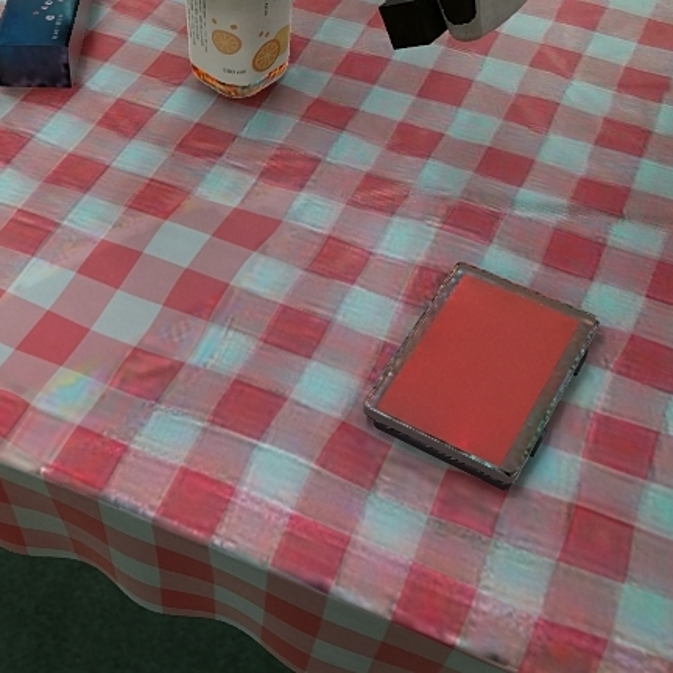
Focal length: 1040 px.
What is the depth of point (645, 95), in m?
0.710
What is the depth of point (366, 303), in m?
0.601
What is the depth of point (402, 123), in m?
0.700
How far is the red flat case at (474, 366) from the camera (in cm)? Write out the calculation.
Physical size ≈ 8.4 cm
Edges: (408, 333), (554, 406)
Size in pixels = √((554 - 408)² + (406 - 333)²) = 163 px
Depth = focal length · physical size / size in pixels = 1040 · 8.4 / 163 = 53.6 cm
